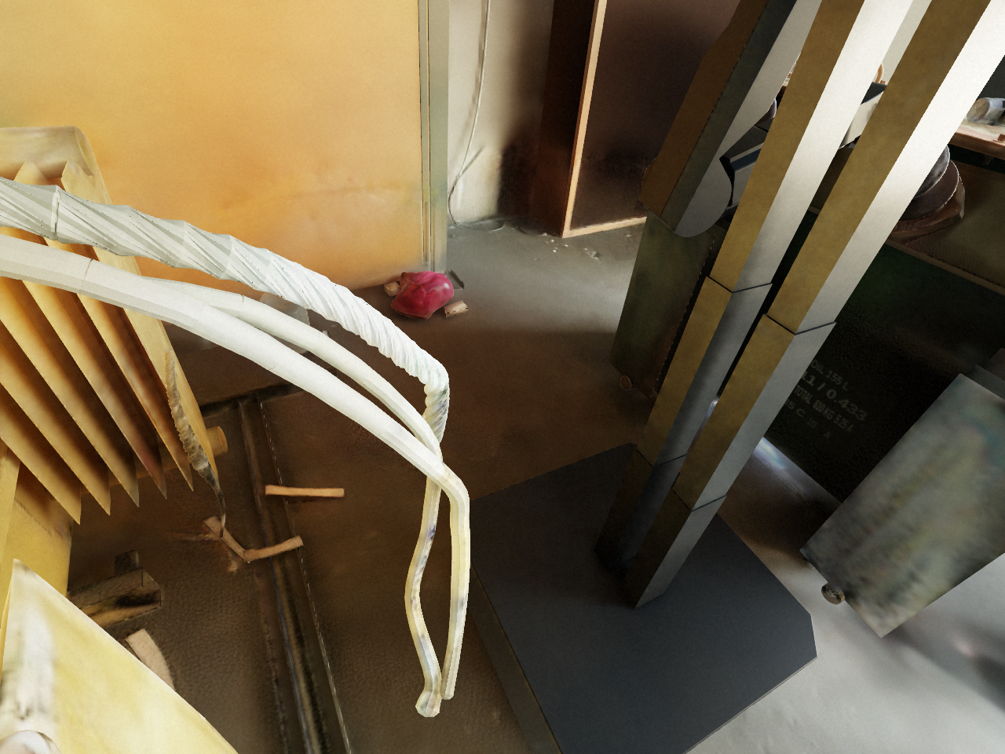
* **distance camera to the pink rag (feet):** 7
